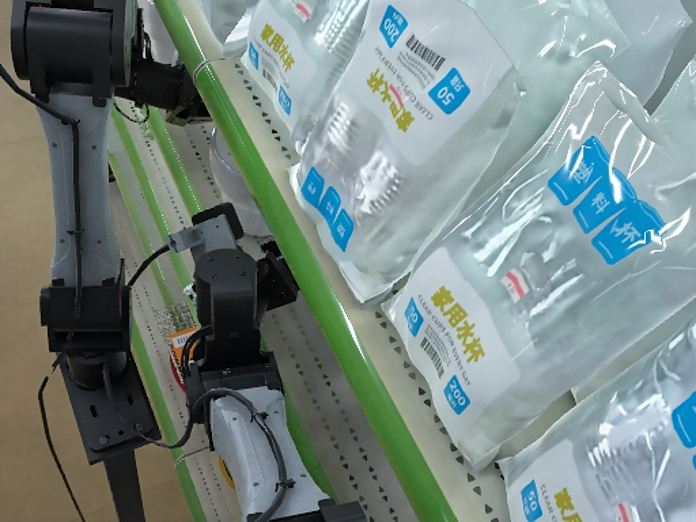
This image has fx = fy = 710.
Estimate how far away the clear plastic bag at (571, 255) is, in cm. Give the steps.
True size ≈ 24.3 cm
Edges: (433, 399), (682, 141)
Apparent size = √((682 - 433)² + (399 - 141)²) = 359 px
Depth = focal length × true size / apparent size = 710 × 24.3 / 359 = 48.1 cm
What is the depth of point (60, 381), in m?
1.846
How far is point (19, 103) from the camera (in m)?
2.370
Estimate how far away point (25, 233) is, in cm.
208.6
